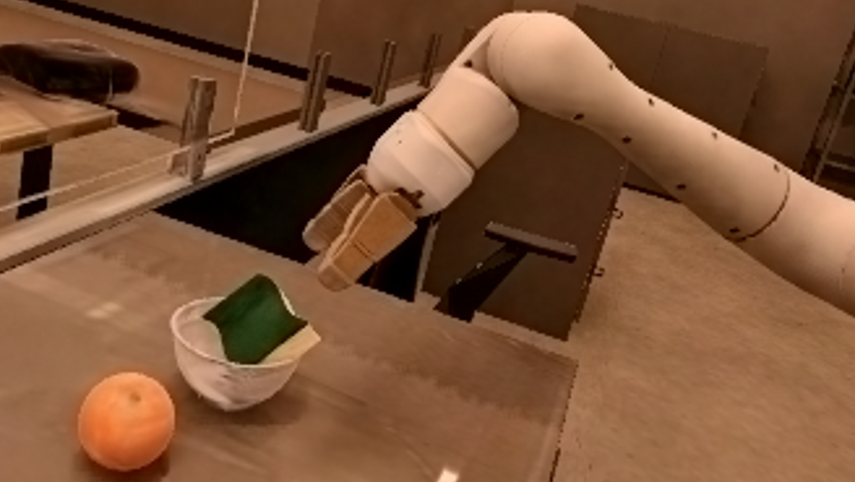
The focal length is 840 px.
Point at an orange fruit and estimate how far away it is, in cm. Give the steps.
Position in the image: (136, 431)
Endpoints: (94, 389), (159, 454)
Span in pixels = sqrt((159 - 94)^2 + (454 - 389)^2) = 92 px
Physical span: about 7.2 cm
Distance = focal length * physical span / span in pixels = 840 * 7.2 / 92 = 65.7 cm
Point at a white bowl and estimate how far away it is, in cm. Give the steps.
Position in the image: (233, 389)
Endpoints: (172, 321), (276, 392)
Span in pixels = sqrt((276 - 172)^2 + (392 - 321)^2) = 126 px
Physical span: about 11.5 cm
Distance = focal length * physical span / span in pixels = 840 * 11.5 / 126 = 76.7 cm
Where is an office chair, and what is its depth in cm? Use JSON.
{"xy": [460, 306], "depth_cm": 199.3}
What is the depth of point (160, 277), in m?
1.006
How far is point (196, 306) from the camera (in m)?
0.814
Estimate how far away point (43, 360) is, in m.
0.790
